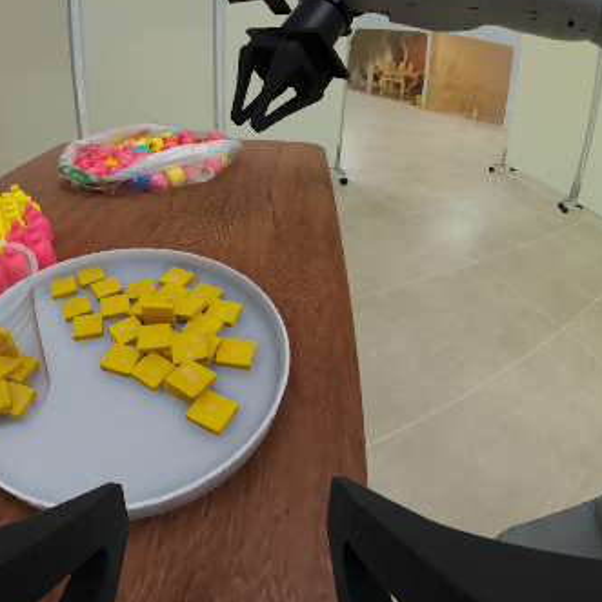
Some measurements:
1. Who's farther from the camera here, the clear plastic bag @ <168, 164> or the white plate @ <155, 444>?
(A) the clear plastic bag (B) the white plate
(A) the clear plastic bag
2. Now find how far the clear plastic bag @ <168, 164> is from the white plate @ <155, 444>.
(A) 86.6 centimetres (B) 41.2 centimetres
(B) 41.2 centimetres
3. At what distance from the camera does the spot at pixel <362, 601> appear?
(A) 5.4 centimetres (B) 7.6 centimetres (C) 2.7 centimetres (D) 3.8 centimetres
(A) 5.4 centimetres
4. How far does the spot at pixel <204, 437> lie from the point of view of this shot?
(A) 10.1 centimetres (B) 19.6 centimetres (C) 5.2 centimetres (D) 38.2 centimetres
(B) 19.6 centimetres
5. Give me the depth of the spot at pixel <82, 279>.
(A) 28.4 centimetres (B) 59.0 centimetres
(A) 28.4 centimetres
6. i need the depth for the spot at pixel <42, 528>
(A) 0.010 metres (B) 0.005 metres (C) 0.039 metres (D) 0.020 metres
(C) 0.039 metres
